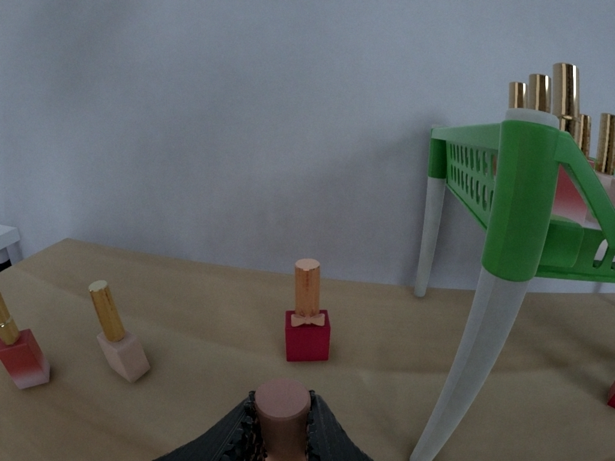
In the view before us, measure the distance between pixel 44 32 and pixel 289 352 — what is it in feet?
2.203

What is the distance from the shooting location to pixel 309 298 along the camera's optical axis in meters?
0.180

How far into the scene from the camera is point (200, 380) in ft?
0.569

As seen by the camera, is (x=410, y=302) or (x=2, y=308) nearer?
(x=2, y=308)

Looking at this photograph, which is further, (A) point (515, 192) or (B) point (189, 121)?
(B) point (189, 121)

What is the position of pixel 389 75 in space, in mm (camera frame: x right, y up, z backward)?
(75, 142, -235)

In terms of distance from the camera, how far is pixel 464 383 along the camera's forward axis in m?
0.084

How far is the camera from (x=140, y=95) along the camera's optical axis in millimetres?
294

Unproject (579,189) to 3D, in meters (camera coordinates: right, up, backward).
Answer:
(0.082, 0.012, -0.060)

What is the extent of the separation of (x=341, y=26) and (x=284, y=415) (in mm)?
293

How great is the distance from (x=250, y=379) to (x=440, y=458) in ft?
0.434

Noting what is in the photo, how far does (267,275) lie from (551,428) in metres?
0.303

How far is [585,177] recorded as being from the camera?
51mm

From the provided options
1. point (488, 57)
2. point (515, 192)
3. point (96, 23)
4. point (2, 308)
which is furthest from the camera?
point (96, 23)

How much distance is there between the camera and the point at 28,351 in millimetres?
125

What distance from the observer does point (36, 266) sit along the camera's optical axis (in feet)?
0.994

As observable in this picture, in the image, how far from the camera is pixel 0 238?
426mm
